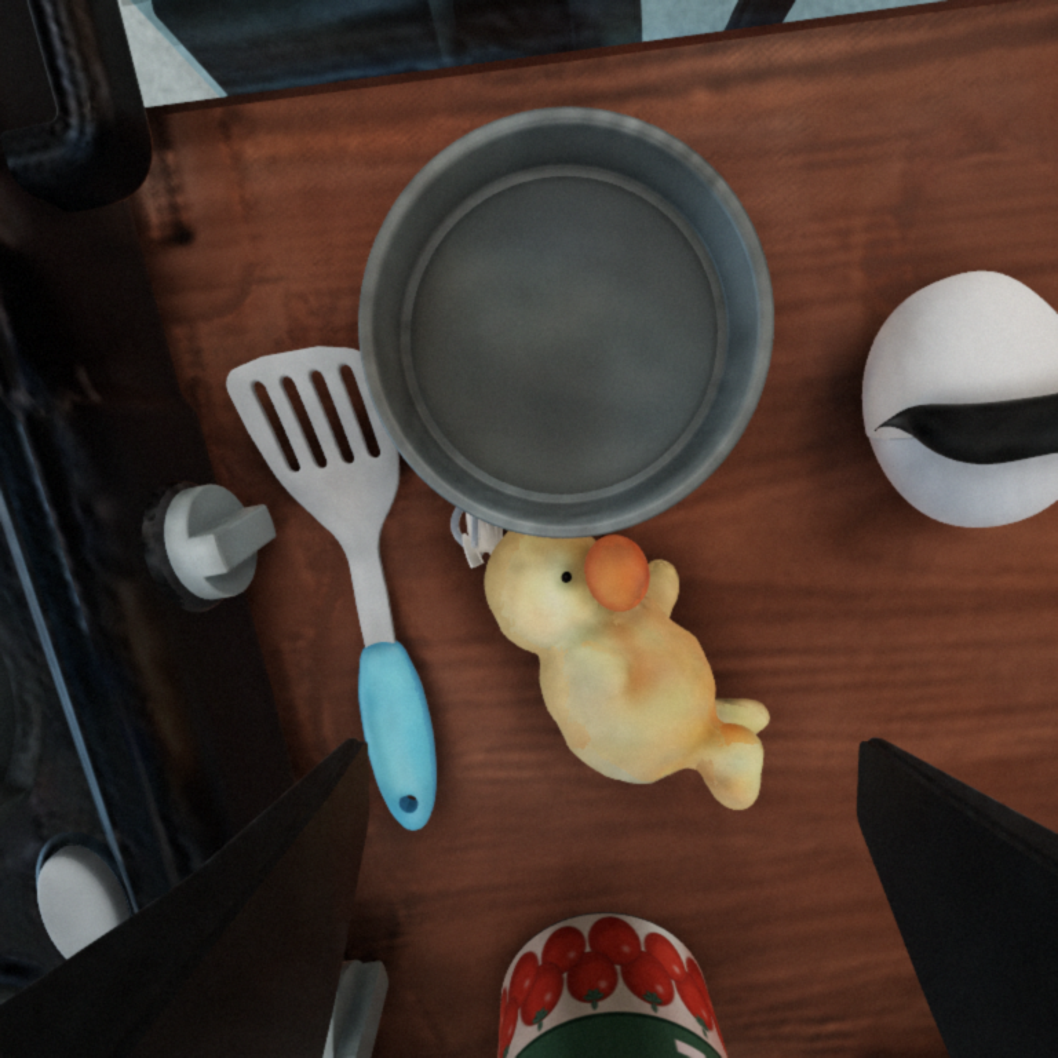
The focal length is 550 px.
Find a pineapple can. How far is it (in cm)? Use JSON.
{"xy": [582, 357], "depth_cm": 9.4}
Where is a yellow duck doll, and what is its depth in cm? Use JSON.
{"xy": [612, 615], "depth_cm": 12.5}
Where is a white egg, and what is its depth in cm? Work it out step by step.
Position in the image: (981, 386)
Edge pixels: (960, 274), (960, 525)
Size in the image = 525 - 274 = 251 px
True size ~ 5.2 cm
Distance from the camera = focal length * true size / size in the image = 550 * 5.2 / 251 = 11.4 cm
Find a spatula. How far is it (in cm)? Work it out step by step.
Position in the image: (396, 708)
Edge pixels: (286, 352), (435, 743)
Size in the image = sqrt((435 - 286)**2 + (743 - 352)**2) = 418 px
True size ~ 10.7 cm
Distance from the camera = focal length * true size / size in the image = 550 * 10.7 / 418 = 14.1 cm
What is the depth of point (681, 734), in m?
0.118
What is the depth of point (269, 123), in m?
0.132
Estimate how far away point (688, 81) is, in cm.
13.0
